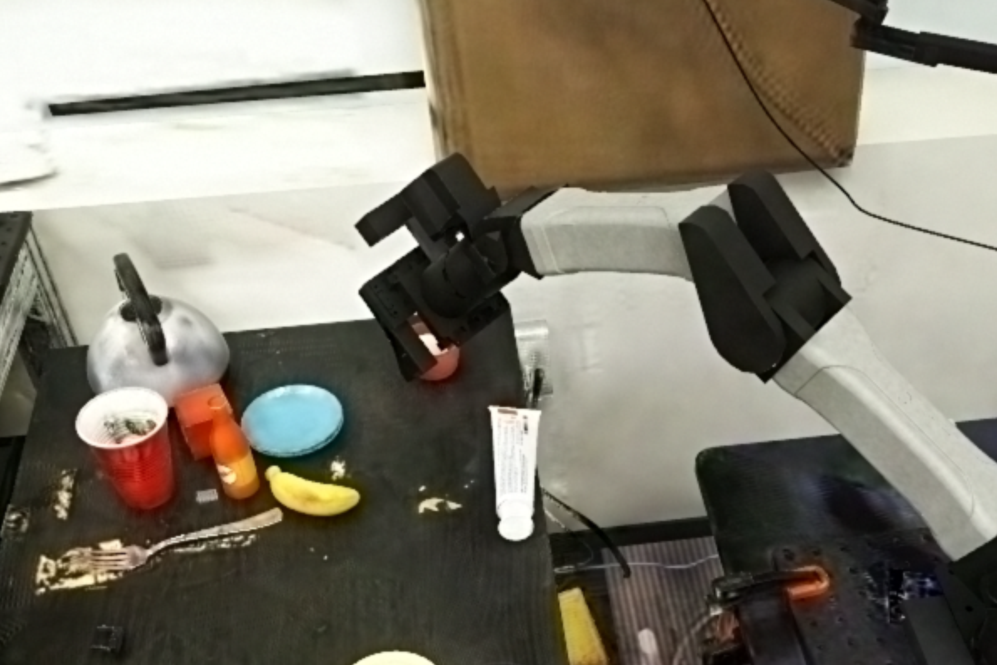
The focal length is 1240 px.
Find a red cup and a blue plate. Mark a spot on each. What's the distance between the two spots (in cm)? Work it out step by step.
Red cup: at (136, 484), depth ≈ 112.8 cm
Blue plate: at (295, 427), depth ≈ 122.6 cm
Difference across the image ≈ 13.4 cm
Depth difference = 122.6 − 112.8 = 9.8 cm
Straight-line distance = √(difference across the image² + depth difference²) = √(13.4² + 9.8²) = 16.6 cm
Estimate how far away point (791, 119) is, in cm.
152.8
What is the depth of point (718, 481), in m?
1.17
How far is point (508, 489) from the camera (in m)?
1.13
